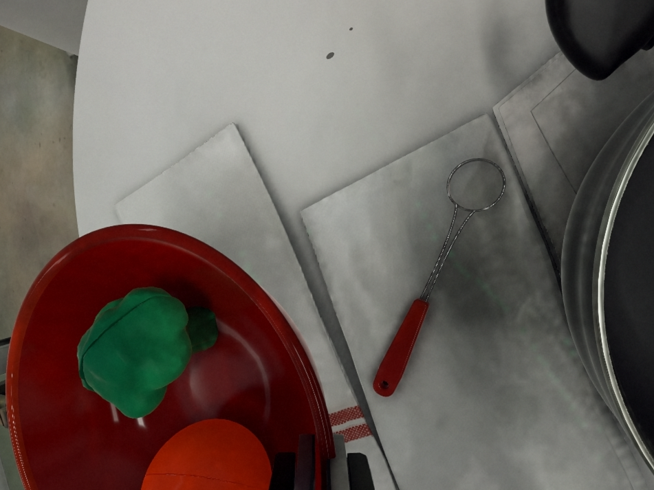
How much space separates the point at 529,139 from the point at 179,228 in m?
0.274

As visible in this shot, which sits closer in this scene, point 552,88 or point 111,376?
point 111,376

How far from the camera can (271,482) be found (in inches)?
4.60

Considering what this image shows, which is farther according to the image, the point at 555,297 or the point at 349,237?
the point at 349,237

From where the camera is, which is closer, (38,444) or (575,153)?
(38,444)

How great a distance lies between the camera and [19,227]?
148.7cm

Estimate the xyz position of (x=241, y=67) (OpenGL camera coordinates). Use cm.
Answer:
(-6.9, 14.2, -31.7)

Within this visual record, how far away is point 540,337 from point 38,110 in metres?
1.734

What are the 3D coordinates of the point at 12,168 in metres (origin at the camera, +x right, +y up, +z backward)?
(-1.189, 0.292, -1.477)

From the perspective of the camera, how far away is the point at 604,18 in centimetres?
14.5

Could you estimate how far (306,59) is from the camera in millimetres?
298

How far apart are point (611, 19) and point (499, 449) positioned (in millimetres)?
247

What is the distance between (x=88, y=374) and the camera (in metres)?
0.155

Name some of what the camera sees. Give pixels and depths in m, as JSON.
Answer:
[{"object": "red-handled kitchen utensil", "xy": [410, 324], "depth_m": 0.273}, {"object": "green toy vegetable", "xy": [139, 330], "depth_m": 0.152}]

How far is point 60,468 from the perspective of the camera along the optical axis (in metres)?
0.185

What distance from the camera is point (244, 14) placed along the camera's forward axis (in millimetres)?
313

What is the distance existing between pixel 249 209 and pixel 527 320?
0.211 metres

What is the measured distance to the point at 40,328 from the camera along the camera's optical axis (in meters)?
0.178
